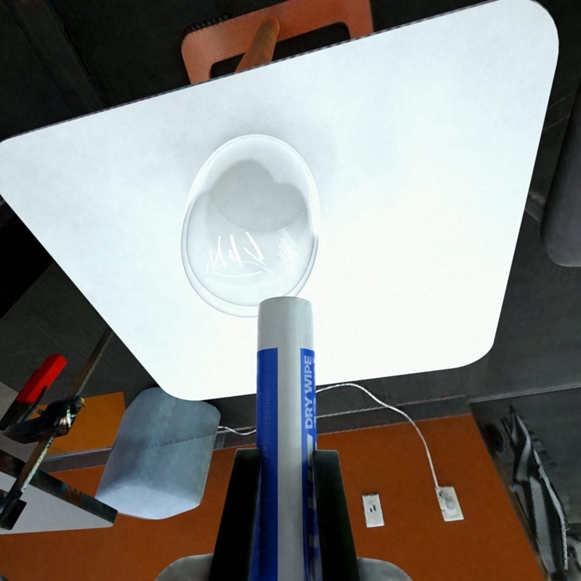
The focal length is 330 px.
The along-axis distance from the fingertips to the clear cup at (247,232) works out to 8.2 centimetres.
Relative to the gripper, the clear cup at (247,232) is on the left.
